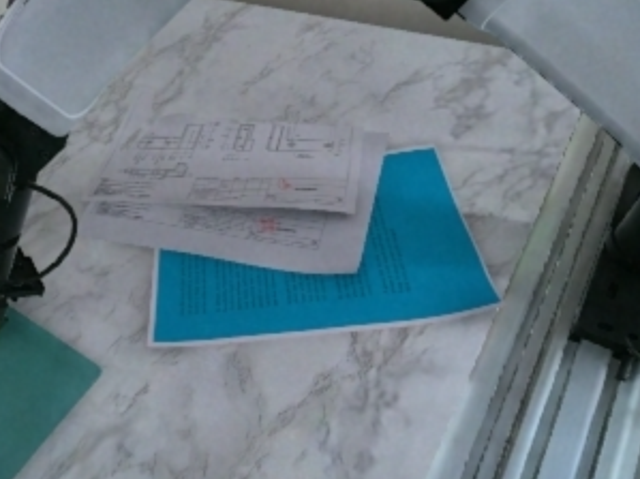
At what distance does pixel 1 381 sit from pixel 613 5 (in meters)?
0.474

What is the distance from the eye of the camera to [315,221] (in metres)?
0.496

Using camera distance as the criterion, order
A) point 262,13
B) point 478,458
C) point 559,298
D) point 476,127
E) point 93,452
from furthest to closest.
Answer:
1. point 262,13
2. point 476,127
3. point 559,298
4. point 478,458
5. point 93,452

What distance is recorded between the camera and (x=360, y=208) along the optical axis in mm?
503

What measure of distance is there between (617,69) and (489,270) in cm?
20.8

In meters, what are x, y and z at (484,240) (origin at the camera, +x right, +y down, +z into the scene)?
(0.141, 0.005, 0.485)

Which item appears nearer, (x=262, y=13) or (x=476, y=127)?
(x=476, y=127)

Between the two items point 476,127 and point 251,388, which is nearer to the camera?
point 251,388

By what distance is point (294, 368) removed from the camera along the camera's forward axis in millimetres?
396

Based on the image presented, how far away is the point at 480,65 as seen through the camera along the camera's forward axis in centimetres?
66.0

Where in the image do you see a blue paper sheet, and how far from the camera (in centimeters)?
[416, 276], 45.5 centimeters

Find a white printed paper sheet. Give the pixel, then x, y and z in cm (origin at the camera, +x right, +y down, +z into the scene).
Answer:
(172,174), at (-17.1, -7.1, 54.1)

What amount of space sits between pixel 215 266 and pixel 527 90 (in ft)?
1.341

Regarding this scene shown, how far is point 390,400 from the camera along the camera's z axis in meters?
0.382

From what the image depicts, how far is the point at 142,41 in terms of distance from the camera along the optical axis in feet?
0.785

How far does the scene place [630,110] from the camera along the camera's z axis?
1.020ft

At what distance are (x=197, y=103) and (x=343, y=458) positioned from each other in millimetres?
464

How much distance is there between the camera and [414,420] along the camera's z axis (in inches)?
14.70

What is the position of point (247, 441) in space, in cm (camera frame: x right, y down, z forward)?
(-5.7, 15.5, 35.6)
